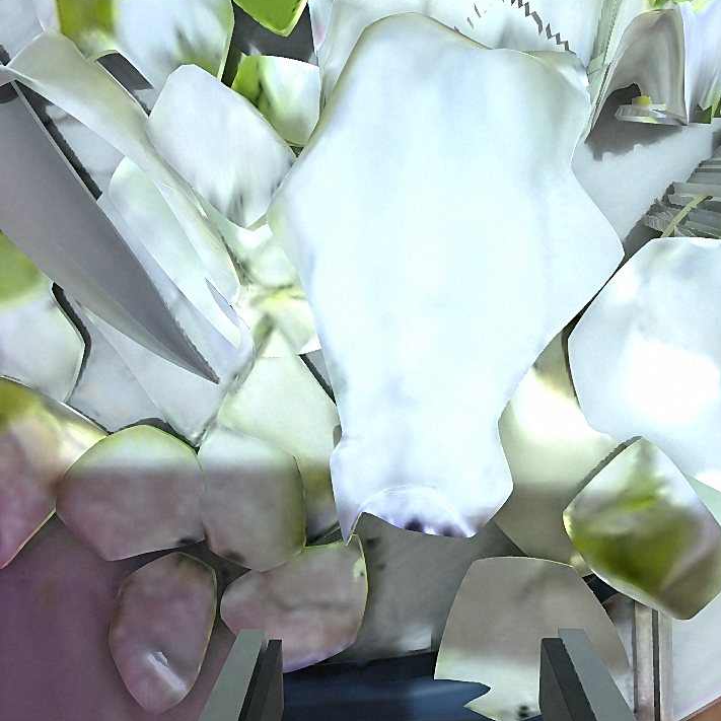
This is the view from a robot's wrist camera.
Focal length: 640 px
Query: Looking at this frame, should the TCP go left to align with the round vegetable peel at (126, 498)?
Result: yes
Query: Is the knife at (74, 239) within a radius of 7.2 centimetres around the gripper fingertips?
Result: no
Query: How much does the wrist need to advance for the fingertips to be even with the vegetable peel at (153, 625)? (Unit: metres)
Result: 0.088 metres
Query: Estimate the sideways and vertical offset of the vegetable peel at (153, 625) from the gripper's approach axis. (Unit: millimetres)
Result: 76 millimetres to the left and 50 millimetres down
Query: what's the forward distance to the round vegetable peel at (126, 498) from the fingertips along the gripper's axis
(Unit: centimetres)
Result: 7.8 centimetres
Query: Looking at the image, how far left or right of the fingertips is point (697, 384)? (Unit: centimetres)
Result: 6.3 centimetres to the right
